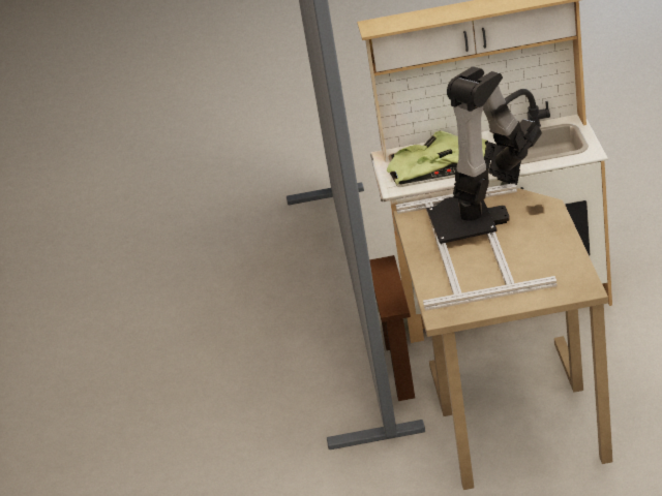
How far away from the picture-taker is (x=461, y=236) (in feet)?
13.167

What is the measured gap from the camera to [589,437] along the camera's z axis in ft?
13.626

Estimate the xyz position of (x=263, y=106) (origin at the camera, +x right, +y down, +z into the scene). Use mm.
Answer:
(-273, -569, 6070)

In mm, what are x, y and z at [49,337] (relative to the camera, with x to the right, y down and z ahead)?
(-924, 293, 4938)

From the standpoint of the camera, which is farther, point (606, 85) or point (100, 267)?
point (606, 85)

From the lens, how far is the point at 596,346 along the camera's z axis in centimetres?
383.9

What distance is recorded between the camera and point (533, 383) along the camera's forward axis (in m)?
4.380

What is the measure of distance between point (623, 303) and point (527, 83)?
746mm

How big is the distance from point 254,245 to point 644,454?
1.698 metres

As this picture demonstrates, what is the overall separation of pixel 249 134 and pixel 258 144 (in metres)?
0.091

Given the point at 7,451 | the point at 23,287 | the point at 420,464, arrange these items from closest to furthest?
the point at 420,464, the point at 7,451, the point at 23,287

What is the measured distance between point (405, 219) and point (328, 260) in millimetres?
930

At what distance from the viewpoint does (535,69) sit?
14.703ft

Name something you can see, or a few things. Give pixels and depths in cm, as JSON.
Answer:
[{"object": "green cloth", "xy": [421, 159], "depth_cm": 442.9}]

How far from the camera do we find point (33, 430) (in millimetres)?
4541

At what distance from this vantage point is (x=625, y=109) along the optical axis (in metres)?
5.629

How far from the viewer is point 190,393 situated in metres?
4.580

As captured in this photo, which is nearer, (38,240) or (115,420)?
(115,420)
